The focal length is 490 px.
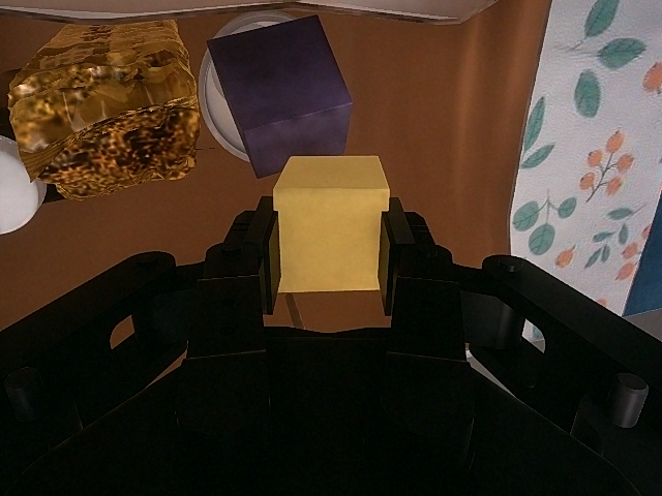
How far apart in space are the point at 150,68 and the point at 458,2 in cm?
10.2

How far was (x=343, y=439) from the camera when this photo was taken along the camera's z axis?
0.068m

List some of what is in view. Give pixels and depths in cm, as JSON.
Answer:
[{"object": "purple cube", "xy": [263, 74], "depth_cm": 21.8}, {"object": "yellow cube", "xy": [323, 227], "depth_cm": 14.5}, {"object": "gold snack pack", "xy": [131, 132], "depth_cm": 16.3}]

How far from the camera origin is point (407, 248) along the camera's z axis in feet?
0.391

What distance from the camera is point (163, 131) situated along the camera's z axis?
0.167 metres

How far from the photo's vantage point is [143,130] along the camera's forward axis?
0.164 m

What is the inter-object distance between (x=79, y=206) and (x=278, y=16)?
5.83 inches

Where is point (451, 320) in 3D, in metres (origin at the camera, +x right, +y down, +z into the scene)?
(0.021, 0.012, 0.083)

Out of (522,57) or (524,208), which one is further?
(524,208)

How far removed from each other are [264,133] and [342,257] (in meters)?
0.092

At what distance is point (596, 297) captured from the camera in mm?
561

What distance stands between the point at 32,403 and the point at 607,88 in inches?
19.21

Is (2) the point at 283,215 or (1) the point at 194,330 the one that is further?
(2) the point at 283,215

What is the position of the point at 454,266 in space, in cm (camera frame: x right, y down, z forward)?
(3.1, 0.5, 12.2)

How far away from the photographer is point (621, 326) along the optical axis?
3.58 inches

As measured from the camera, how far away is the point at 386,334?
0.091 m

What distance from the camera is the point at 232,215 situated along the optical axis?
10.27 inches

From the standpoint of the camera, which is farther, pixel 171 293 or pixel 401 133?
pixel 401 133
